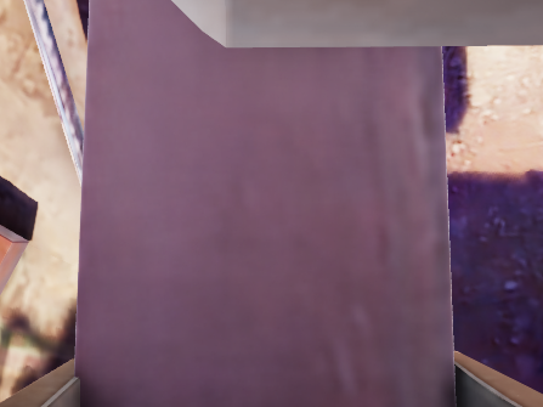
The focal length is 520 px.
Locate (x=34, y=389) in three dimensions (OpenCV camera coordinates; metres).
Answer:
(-0.038, 0.030, 0.080)

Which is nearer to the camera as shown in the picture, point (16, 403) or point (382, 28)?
point (382, 28)

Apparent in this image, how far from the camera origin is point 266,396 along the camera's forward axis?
0.089 m

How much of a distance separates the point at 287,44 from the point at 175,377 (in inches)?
3.04

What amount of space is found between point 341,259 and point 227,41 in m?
0.073

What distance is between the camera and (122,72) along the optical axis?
8.6 centimetres

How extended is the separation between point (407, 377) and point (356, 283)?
0.061 ft

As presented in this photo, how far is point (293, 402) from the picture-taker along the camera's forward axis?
90 millimetres

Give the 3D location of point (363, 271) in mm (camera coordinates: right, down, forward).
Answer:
(16, 12, 91)

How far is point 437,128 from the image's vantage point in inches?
3.62

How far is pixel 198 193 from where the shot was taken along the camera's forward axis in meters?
0.088

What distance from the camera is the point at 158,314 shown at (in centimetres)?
8.7

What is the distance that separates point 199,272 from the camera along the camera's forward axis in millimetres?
88

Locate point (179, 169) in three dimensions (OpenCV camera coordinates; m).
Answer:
(-0.016, -0.006, 0.088)

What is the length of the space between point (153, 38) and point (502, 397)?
80 millimetres

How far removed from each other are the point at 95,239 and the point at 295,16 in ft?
0.246

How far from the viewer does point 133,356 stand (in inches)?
3.42

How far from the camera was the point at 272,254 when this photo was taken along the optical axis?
0.089 meters

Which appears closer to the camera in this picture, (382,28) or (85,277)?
(382,28)
